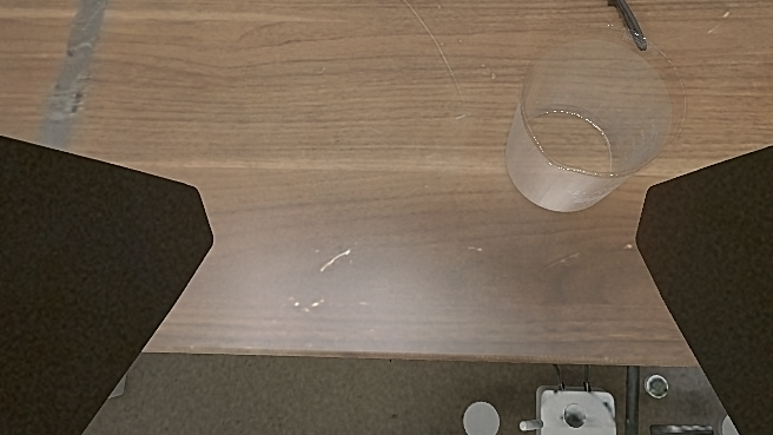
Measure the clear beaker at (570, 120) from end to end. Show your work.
Real span: about 10.2 cm
Edges: (506, 162), (669, 57)
Span in the image = sqrt((669 - 506)^2 + (162 - 57)^2) = 194 px
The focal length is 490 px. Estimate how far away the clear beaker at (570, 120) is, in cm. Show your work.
Distance = focal length * real span / span in the image = 490 * 10.2 / 194 = 25.8 cm
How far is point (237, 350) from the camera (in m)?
0.28
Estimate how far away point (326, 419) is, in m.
1.05
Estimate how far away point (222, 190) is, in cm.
30.3
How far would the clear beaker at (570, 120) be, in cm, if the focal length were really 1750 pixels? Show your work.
Distance = focal length * real span / span in the image = 1750 * 10.2 / 194 = 92.0 cm
